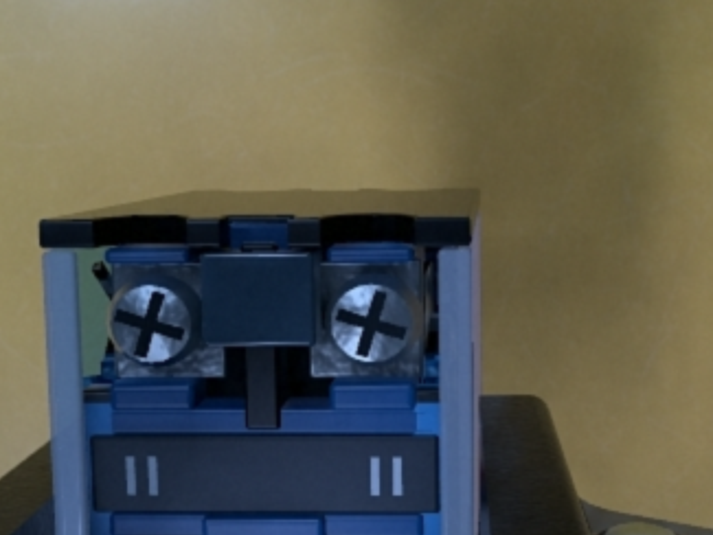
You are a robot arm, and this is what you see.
the spot at pixel column 569, row 400 depth: 166 mm
shallower of the spot at pixel column 183, row 314 and the spot at pixel column 310, row 112: the spot at pixel column 183, row 314
camera-to-spot at pixel column 619, row 150 distance: 161 mm
